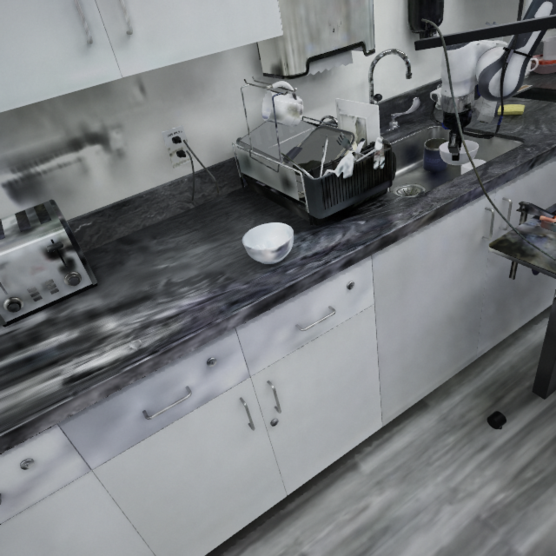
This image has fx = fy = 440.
Give the depth of the point at x=226, y=325 relative to the camera. Report lengths in centimetres.
96

Could you estimate how far the black dish rack at x=358, y=192 is from the camera in centimetres?
116

How far is the kitchen drawer at x=274, y=325 located from the point at x=466, y=516 in centimetres?
92

The kitchen drawer at x=274, y=325 is how far from the camera in centimetres?
105

How far off is the point at x=375, y=453 from whoever took this picture in centimetres?
158

how much deeper in the frame is the point at x=466, y=516 than the point at x=98, y=364
Report lengths in centimetres.
46

